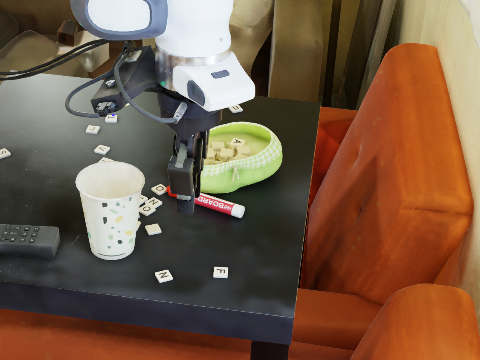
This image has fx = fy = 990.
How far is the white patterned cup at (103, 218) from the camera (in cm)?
133.0
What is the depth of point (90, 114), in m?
1.086
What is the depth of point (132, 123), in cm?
160.7
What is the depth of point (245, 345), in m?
1.540
